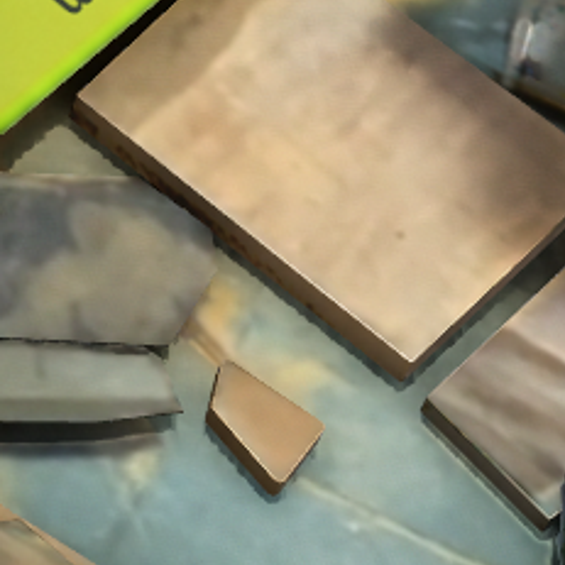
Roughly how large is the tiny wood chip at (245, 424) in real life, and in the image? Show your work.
Actual size ≈ 2.4 cm
Opposite edges: (210, 401), (302, 462)
Apparent size = √((302 - 210)² + (462 - 401)²) = 110 px
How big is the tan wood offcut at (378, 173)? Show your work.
Actual size ≈ 9.8 cm
Opposite edges: (170, 7), (510, 279)
Apparent size = √((510 - 170)² + (279 - 7)²) = 435 px
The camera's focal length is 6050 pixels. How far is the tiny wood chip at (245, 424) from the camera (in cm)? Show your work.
Depth = focal length × actual size / apparent size = 6050 × 2.4 / 110 = 132.0 cm
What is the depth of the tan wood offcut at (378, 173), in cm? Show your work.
Depth = focal length × actual size / apparent size = 6050 × 9.8 / 435 = 136.3 cm
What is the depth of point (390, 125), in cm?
135.2
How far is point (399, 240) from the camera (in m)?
1.333
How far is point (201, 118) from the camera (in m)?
1.335
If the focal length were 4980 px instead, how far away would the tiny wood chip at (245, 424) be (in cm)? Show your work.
Depth = focal length × actual size / apparent size = 4980 × 2.4 / 110 = 108.7 cm
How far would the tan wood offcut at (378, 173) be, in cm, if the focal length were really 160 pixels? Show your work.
Depth = focal length × actual size / apparent size = 160 × 9.8 / 435 = 3.6 cm
